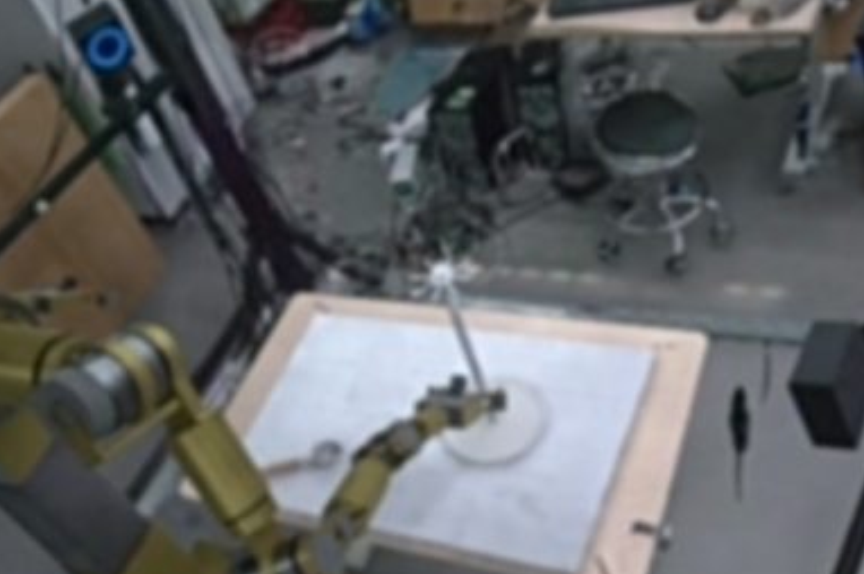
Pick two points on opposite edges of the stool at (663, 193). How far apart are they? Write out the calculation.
True size ≈ 53.0 cm
Endpoints: (659, 90), (667, 273)
Size in the image = √((667 − 659)² + (273 − 90)²) = 183 px
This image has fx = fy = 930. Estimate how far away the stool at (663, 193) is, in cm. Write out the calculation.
Depth = focal length × true size ÷ size in the image = 930 × 53.0 ÷ 183 = 269.3 cm
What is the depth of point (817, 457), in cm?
231.2
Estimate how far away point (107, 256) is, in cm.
329.9
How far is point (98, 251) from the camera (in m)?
3.260
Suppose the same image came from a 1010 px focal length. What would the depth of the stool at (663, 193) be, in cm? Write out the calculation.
Depth = focal length × true size ÷ size in the image = 1010 × 53.0 ÷ 183 = 292.5 cm
